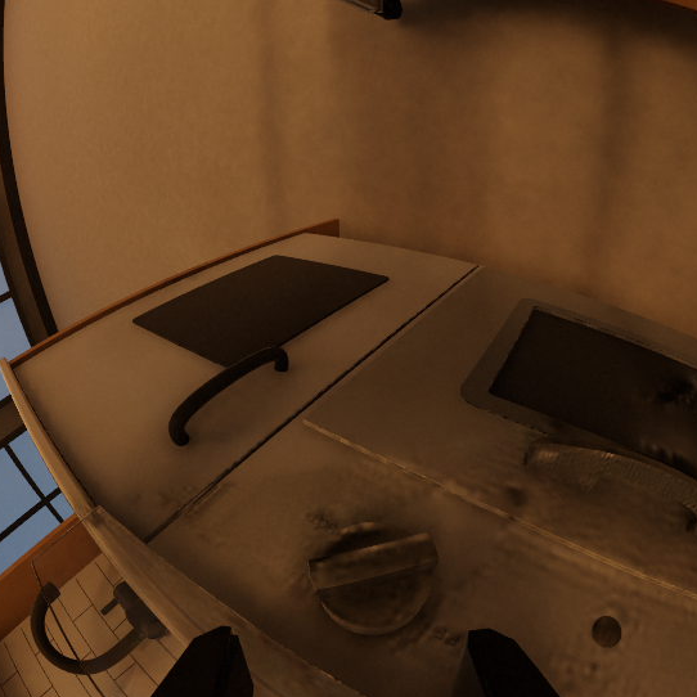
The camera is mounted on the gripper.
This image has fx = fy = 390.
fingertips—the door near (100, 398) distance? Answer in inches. About 9 in
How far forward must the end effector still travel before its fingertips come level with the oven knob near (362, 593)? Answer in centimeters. About 3 cm
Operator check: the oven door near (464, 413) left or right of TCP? Right
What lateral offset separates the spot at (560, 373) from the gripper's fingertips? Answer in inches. Right by 6 in
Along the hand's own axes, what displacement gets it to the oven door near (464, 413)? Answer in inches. Right by 2 in, up by 1 in, forward by 5 in
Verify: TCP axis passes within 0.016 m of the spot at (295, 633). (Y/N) N
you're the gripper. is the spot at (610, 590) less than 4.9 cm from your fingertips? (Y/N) N
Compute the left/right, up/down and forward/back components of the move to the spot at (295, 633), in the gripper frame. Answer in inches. Left by 1 in, down by 1 in, forward by 1 in
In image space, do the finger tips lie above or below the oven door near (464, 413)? Below
